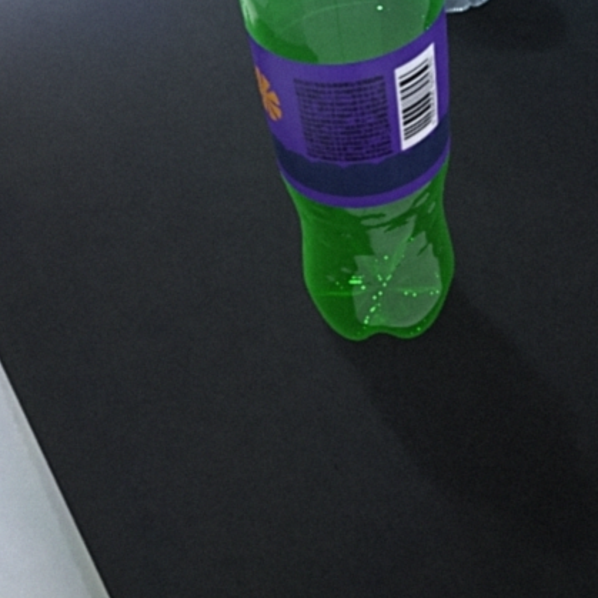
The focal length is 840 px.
<question>is pixel (594, 239) behind the green soda bottle at (341, 53) depth-wise
Reply YES or NO.</question>
<answer>YES.</answer>
<question>What's the range from the camera to pixel (254, 567)?</question>
<answer>313 millimetres.</answer>
<question>how far apart the green soda bottle at (341, 53) and pixel (597, 230)</question>
<answer>196 millimetres.</answer>
